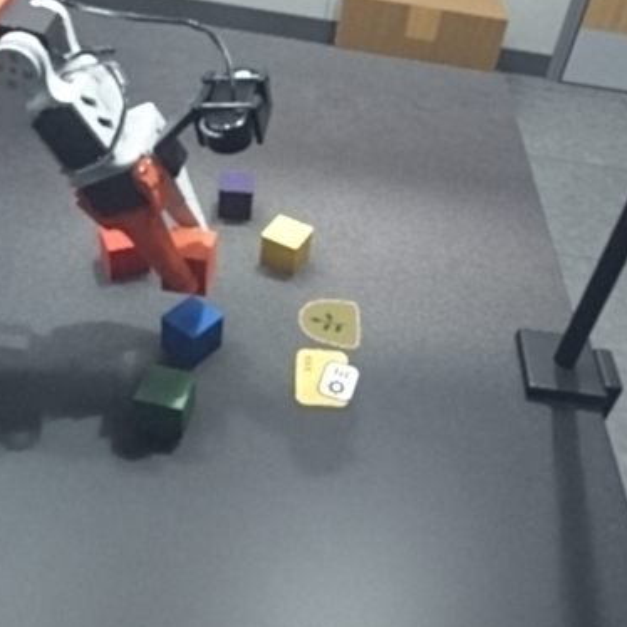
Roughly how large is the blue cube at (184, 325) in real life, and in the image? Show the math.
True size: about 4.4 cm
Edge pixels: (165, 313), (217, 348)
Size in pixels = sqrt((217 - 165)^2 + (348 - 313)^2) = 63 px
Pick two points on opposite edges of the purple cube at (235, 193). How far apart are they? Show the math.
True size: about 3.9 cm
Edge pixels: (234, 219), (236, 172)
Size in pixels = sqrt((236 - 234)^2 + (219 - 172)^2) = 47 px
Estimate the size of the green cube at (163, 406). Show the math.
True size: about 3.9 cm
Edge pixels: (157, 434), (172, 369)
Size in pixels = sqrt((172 - 157)^2 + (434 - 369)^2) = 67 px
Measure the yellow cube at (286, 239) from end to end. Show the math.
True size: about 4.1 cm
Edge pixels: (275, 269), (294, 221)
Size in pixels = sqrt((294 - 275)^2 + (269 - 221)^2) = 52 px
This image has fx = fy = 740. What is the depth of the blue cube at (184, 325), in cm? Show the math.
Depth = focal length * true size / size in pixels = 740 * 4.4 / 63 = 51.7 cm
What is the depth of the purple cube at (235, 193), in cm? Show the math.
Depth = focal length * true size / size in pixels = 740 * 3.9 / 47 = 61.4 cm
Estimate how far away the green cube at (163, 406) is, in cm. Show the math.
Depth = focal length * true size / size in pixels = 740 * 3.9 / 67 = 43.1 cm
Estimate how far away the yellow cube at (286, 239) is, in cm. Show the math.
Depth = focal length * true size / size in pixels = 740 * 4.1 / 52 = 58.3 cm
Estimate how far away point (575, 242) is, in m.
1.967
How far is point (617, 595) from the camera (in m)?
0.407
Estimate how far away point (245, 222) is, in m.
0.622
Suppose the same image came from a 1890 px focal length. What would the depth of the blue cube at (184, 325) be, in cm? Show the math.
Depth = focal length * true size / size in pixels = 1890 * 4.4 / 63 = 132.0 cm
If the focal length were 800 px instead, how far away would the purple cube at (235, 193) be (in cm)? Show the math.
Depth = focal length * true size / size in pixels = 800 * 3.9 / 47 = 66.4 cm
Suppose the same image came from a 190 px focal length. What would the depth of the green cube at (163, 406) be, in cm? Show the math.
Depth = focal length * true size / size in pixels = 190 * 3.9 / 67 = 11.1 cm
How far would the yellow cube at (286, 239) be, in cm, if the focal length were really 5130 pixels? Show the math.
Depth = focal length * true size / size in pixels = 5130 * 4.1 / 52 = 404.5 cm
